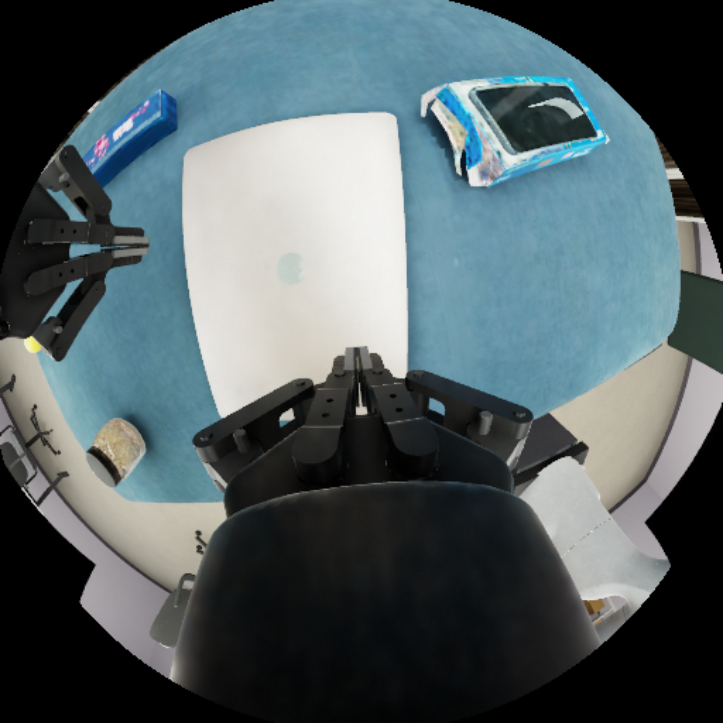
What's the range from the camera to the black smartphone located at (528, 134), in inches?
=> Estimated at 5.0in.
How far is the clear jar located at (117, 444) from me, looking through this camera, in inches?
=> 8.6in, roughly.
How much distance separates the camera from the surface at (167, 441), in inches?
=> The camera is 11.3in from the surface at (167, 441).
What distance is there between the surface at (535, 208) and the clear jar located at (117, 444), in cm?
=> Approximately 58.4cm.
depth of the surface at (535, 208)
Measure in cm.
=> Its depth is about 19.8cm.
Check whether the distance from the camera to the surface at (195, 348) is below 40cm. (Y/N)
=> Y
